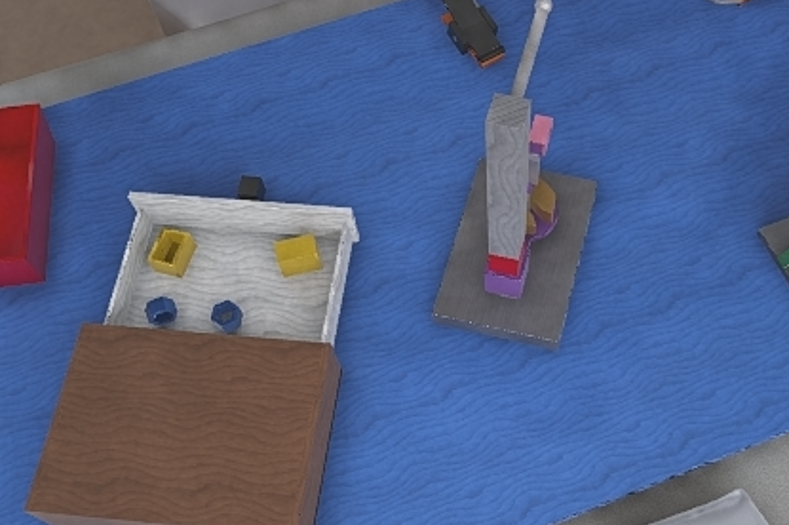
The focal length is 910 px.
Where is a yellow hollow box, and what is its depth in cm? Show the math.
Pixel: (172, 250)
Endpoints: (162, 273), (181, 232)
Size in pixels = sqrt((181 - 162)^2 + (273 - 232)^2) = 45 px
Real size: about 3.6 cm
Distance = focal length * real size / size in pixels = 910 * 3.6 / 45 = 72.8 cm
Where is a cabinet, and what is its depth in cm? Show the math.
Pixel: (257, 457)
Endpoints: (78, 338), (339, 385)
Size in pixels = sqrt((339 - 78)^2 + (385 - 338)^2) = 265 px
Real size: about 19.1 cm
Distance = focal length * real size / size in pixels = 910 * 19.1 / 265 = 65.6 cm
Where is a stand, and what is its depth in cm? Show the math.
Pixel: (500, 293)
Endpoints: (481, 157), (596, 186)
Size in pixels = sqrt((596 - 481)^2 + (186 - 157)^2) = 119 px
Real size: about 9.8 cm
Distance = focal length * real size / size in pixels = 910 * 9.8 / 119 = 74.9 cm
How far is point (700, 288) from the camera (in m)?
0.73
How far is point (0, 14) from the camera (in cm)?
143.2
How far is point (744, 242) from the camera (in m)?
0.74
